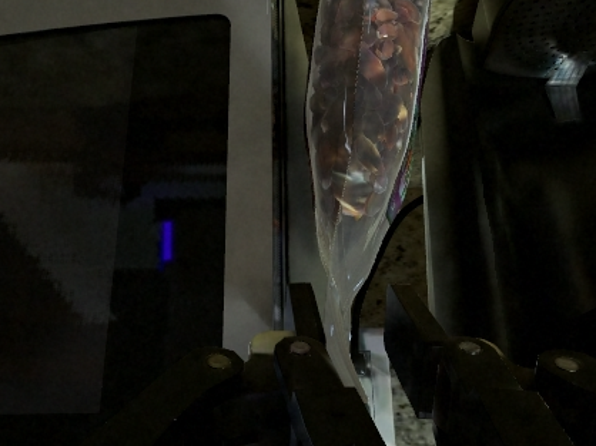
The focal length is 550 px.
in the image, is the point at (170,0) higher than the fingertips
yes
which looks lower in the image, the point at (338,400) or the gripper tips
the point at (338,400)
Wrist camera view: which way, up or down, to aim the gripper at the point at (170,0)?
up
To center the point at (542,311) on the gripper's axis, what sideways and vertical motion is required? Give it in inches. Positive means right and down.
(5.1, 2.2)
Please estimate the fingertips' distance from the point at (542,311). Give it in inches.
7.2
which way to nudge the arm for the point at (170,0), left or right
left
